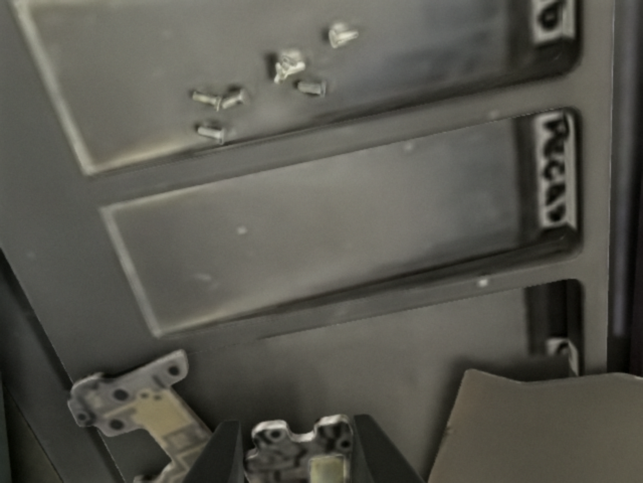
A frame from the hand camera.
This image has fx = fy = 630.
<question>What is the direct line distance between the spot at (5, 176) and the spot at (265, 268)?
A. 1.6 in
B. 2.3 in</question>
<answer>A</answer>
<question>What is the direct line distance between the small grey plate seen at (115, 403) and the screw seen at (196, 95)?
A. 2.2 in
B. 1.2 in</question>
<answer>A</answer>
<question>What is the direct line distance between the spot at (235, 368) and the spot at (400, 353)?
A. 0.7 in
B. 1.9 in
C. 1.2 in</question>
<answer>C</answer>
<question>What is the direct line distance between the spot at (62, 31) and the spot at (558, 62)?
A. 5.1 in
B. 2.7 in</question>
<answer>B</answer>
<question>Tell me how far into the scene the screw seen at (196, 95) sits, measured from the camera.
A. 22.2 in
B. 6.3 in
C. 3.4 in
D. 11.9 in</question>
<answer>C</answer>
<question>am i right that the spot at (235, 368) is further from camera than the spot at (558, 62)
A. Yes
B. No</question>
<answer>A</answer>
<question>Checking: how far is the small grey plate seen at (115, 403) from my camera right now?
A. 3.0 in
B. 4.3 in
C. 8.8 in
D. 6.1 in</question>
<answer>B</answer>
